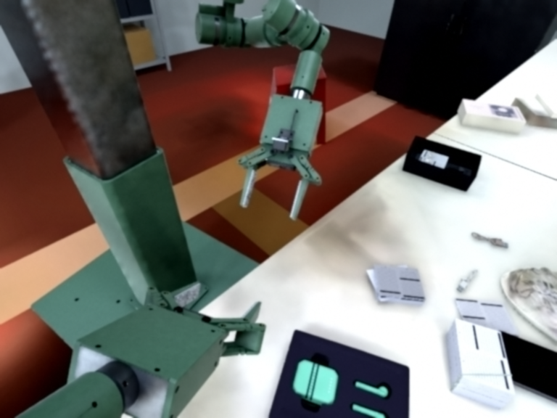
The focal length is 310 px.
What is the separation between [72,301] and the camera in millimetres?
979

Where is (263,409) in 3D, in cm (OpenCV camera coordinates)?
(-2.0, 27.1, 41.5)

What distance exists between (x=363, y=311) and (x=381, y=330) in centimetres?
4.0

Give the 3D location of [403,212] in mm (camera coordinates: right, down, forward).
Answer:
(290, 9, 710)

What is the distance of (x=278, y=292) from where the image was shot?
54.7 cm

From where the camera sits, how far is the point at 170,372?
0.758 feet

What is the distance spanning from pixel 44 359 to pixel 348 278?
124.1 cm

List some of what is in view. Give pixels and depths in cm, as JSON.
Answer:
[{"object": "mint green charging case", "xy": [314, 382], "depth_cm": 39.8}, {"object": "white box", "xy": [481, 110], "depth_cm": 102.0}, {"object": "black rectangular container", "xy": [462, 179], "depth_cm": 75.8}]

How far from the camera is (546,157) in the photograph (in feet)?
2.97

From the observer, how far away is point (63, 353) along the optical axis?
3.834 ft

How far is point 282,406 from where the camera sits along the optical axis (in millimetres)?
378

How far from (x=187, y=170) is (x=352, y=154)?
3.856 ft

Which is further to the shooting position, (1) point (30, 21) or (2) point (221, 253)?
(2) point (221, 253)

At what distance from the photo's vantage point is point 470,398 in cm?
42.9

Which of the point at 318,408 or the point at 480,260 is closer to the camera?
the point at 318,408

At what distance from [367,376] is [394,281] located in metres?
0.19

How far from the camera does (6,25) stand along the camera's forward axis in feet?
1.45
